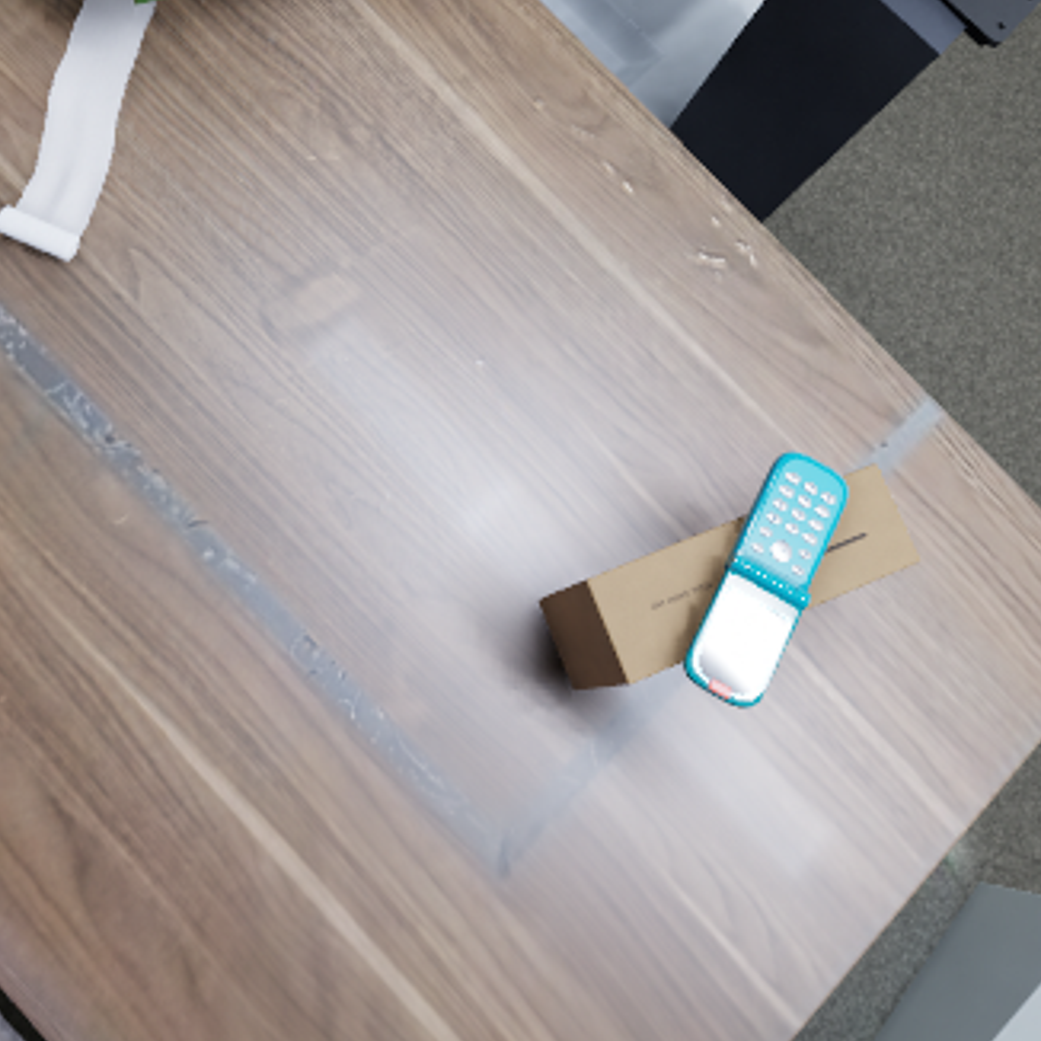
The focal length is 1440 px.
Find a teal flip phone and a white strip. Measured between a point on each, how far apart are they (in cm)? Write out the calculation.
Teal flip phone: at (748, 656), depth ≈ 82.9 cm
White strip: at (75, 110), depth ≈ 102.1 cm
Offset in the image plane ≈ 55.9 cm
Depth offset = 102.1 - 82.9 = 19.2 cm
Distance = sqrt(offset in the image plane^2 + depth offset^2) = sqrt(55.9^2 + 19.2^2) = 59.1 cm
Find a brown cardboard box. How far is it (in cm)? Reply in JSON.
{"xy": [624, 611], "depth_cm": 84.9}
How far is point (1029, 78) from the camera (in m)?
2.159
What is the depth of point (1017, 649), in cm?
102.7
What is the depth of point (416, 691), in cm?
95.6
